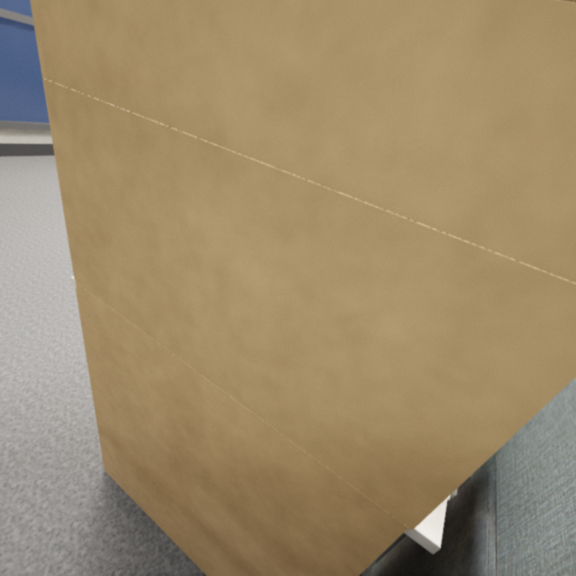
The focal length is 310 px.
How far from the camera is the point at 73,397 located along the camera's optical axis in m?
1.025

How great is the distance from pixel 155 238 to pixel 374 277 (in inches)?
10.62

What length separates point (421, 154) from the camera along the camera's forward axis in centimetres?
20.5

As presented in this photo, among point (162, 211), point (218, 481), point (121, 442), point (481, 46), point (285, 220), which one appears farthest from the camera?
point (121, 442)

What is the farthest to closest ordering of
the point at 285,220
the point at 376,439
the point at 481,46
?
1. the point at 376,439
2. the point at 285,220
3. the point at 481,46

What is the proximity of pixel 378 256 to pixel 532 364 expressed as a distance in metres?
0.128

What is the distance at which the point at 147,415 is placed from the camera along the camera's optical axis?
580 millimetres

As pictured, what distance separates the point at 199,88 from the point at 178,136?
4.9 centimetres

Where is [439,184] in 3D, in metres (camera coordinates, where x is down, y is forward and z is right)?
(-0.069, 0.206, 0.101)

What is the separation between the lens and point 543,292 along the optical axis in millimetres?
196

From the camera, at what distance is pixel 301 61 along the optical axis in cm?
22.3

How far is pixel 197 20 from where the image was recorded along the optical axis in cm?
25.2

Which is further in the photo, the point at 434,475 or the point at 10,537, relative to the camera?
the point at 10,537

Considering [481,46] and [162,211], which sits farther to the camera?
[162,211]

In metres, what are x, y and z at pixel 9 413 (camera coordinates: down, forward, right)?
(0.381, 0.937, -0.845)

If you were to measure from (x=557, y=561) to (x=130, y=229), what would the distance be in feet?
1.894

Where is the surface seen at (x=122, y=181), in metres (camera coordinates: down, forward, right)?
(-0.128, 0.371, -0.199)

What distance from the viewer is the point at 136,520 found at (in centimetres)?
79.4

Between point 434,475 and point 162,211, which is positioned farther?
point 162,211

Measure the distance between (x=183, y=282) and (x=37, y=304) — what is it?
134.1 centimetres

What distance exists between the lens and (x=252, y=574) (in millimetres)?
595

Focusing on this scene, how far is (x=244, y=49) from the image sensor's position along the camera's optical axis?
0.241 meters

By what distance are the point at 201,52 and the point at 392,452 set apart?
1.329 ft
